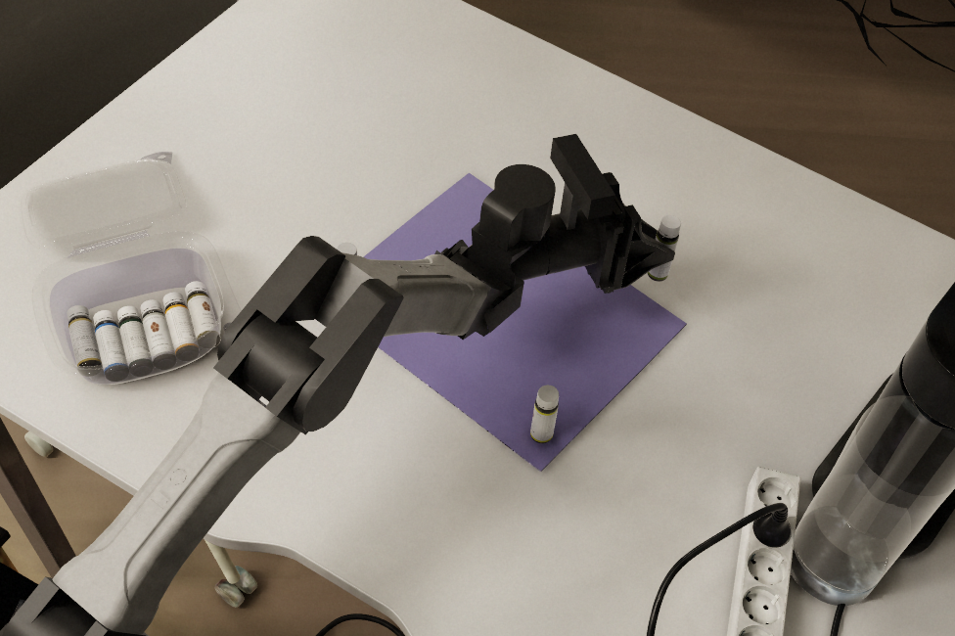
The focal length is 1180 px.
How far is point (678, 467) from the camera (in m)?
1.228
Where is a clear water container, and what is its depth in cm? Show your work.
Pixel: (831, 541)
Endpoints: (819, 490), (906, 546)
Apparent span = √((906 - 819)² + (546 - 490)²) = 103 px
Actual span ≈ 9.2 cm
Distance from the camera = focal length × actual span / apparent span = 1180 × 9.2 / 103 = 105.4 cm
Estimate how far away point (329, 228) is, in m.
1.350
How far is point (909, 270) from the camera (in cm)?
141.9
